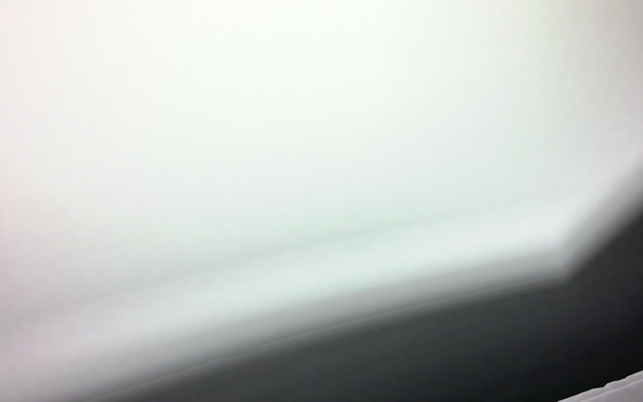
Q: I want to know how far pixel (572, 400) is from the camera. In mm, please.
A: 260 millimetres
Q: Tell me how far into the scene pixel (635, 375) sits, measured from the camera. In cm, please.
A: 27.0 centimetres
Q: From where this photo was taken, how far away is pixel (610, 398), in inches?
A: 9.7 inches
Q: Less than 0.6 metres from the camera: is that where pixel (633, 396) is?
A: yes
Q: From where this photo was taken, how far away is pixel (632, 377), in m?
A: 0.270 metres
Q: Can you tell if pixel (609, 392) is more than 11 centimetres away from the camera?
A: yes
